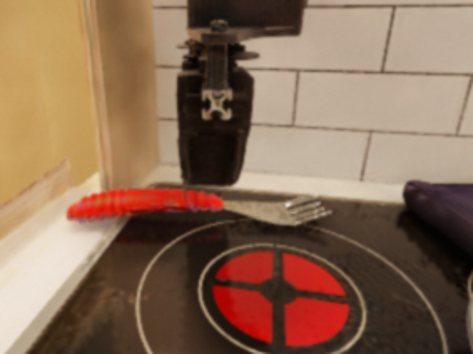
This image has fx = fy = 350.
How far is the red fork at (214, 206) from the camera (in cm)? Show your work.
True size ≈ 13.1 cm
Endpoints: (71, 204), (327, 209)
Apparent size = √((327 − 71)² + (209 − 204)²) = 256 px
Distance = focal length × true size ÷ apparent size = 350 × 13.1 ÷ 256 = 17.9 cm
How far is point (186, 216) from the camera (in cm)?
18.9
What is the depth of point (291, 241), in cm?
16.7
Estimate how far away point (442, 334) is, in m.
0.116
